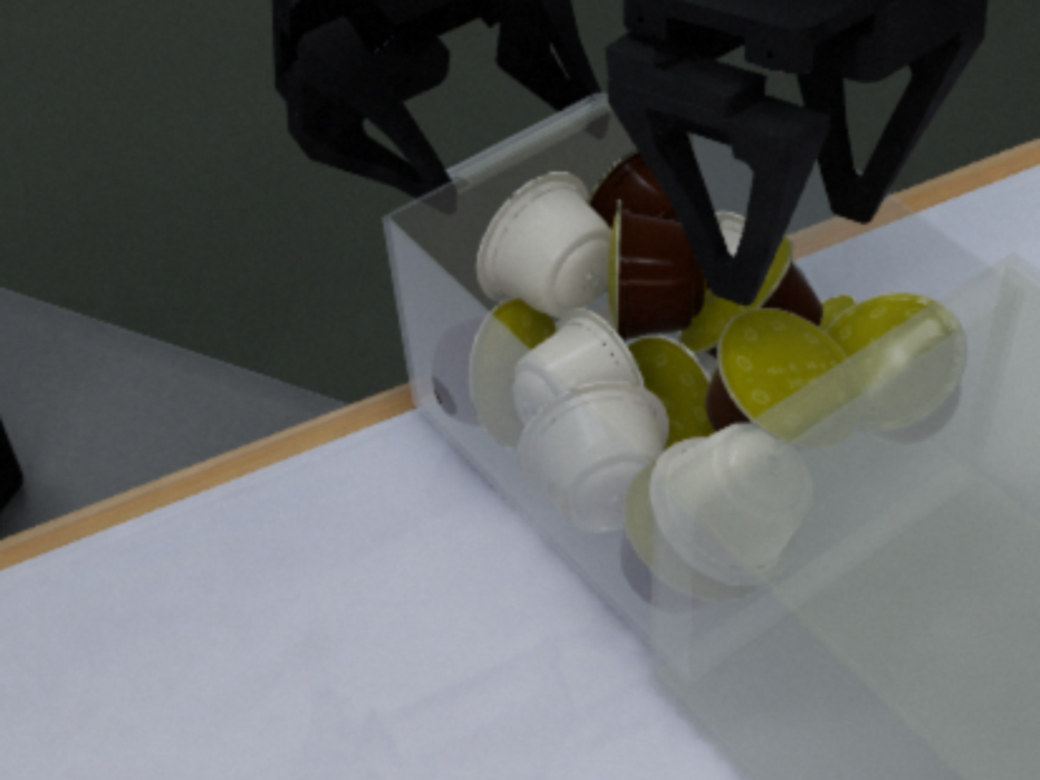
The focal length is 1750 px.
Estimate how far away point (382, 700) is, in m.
0.596
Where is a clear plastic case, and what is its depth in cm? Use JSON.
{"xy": [910, 549], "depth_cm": 50.2}
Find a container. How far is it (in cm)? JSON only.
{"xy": [612, 490], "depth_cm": 56.4}
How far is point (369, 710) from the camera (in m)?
0.593
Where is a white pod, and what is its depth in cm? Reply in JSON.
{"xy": [569, 271], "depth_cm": 63.8}
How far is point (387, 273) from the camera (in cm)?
158.0
